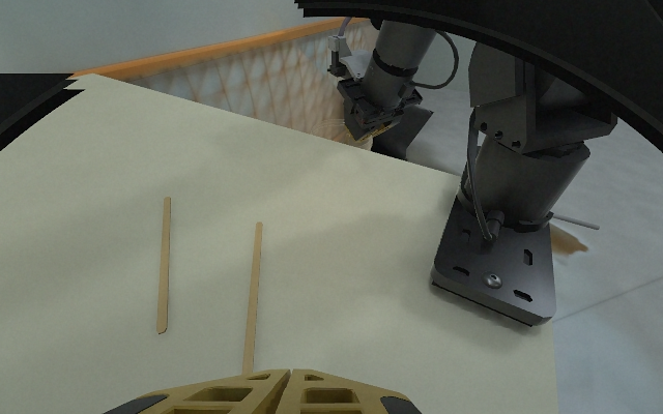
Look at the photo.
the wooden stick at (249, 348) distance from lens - 16 cm
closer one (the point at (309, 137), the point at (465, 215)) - the point at (465, 215)
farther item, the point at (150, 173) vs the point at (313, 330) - the point at (150, 173)
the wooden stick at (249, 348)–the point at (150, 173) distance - 23 cm
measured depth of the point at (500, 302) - 16 cm
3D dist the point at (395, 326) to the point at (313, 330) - 5 cm
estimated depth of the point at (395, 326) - 17 cm
